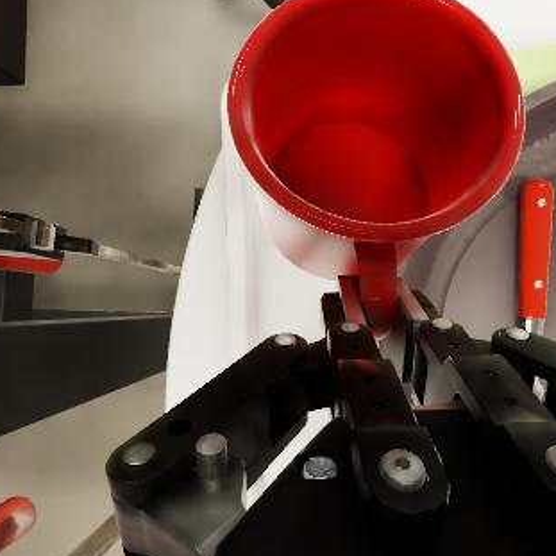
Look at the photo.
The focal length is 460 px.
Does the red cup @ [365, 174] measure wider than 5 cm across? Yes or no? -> yes
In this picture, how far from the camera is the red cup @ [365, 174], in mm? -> 217 mm
